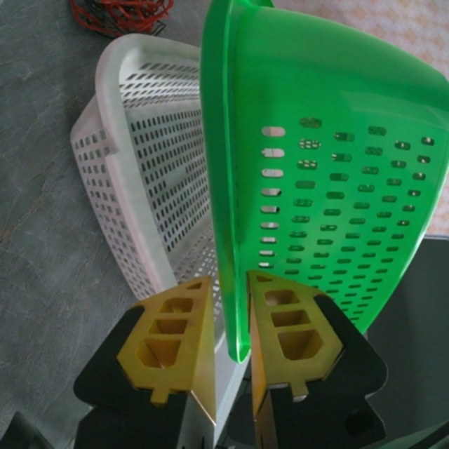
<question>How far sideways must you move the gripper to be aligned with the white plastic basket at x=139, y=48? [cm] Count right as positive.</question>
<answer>-4.7</answer>
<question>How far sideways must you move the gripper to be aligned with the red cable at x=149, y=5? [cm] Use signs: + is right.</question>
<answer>-7.6</answer>
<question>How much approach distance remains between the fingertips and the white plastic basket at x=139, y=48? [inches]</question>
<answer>1.9</answer>
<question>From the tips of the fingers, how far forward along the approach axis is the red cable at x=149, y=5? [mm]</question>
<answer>158</answer>
